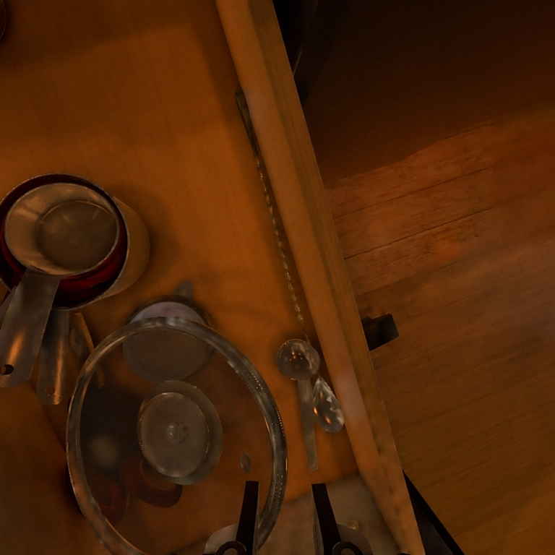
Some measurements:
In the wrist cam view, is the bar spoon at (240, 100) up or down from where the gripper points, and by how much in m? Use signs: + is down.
-0.264

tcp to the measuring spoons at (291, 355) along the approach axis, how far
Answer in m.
0.104

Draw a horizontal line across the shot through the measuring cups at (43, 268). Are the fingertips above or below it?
below

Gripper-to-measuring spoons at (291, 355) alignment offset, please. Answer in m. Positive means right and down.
(+0.009, -0.052)

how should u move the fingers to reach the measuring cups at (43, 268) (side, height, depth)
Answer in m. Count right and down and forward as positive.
(-0.151, -0.124, +0.018)

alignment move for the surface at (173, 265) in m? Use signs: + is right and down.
(-0.092, -0.133)

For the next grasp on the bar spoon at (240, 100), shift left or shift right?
left

